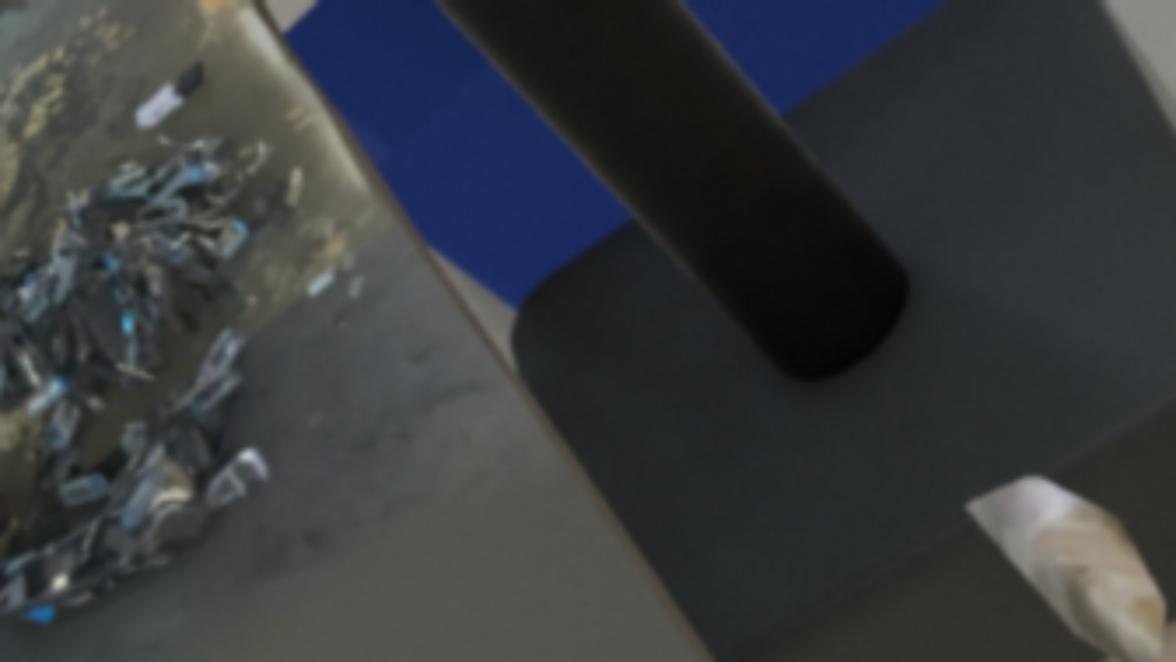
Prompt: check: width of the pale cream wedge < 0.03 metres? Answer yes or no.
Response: No.

